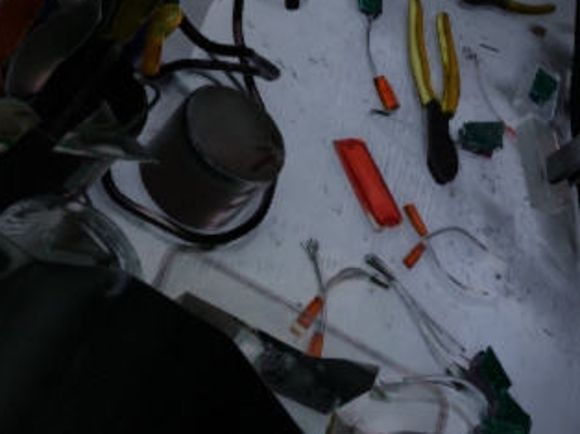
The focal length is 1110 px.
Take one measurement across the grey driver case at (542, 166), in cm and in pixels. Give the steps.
Actual size ≈ 7.4 cm
Edges: (529, 114), (554, 213)
Size in pixels = √((554 - 529)² + (213 - 114)²) = 102 px
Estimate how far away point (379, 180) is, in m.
0.778
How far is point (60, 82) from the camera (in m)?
0.600
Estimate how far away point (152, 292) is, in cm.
43.5
